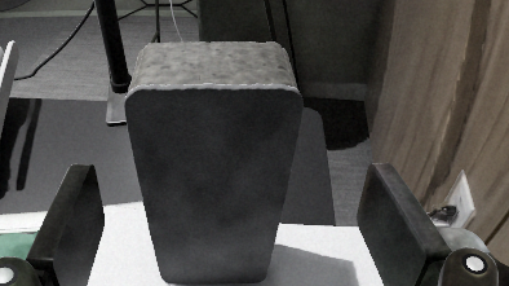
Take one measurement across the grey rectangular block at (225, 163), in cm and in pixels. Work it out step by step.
Physical size ~ 5.2 cm
Opposite edges: (134, 163), (291, 163)
Size in pixels = 291 - 134 = 157 px
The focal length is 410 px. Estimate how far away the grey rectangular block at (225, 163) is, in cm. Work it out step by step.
Distance = focal length * physical size / size in pixels = 410 * 5.2 / 157 = 13.6 cm
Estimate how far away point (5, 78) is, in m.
0.346
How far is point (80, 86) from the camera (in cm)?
170.0
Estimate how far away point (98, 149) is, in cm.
35.2
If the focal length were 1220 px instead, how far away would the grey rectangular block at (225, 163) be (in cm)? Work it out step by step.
Distance = focal length * physical size / size in pixels = 1220 * 5.2 / 157 = 40.4 cm
